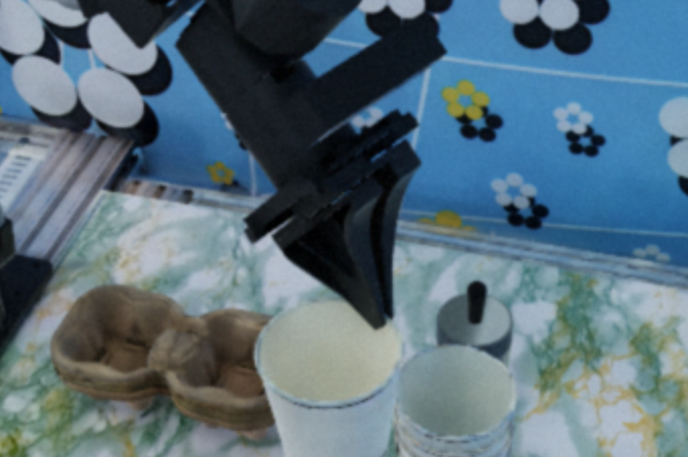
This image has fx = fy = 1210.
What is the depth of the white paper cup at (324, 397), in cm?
72.2
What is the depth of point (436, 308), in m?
1.147
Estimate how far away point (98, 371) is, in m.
1.008
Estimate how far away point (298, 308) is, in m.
0.746
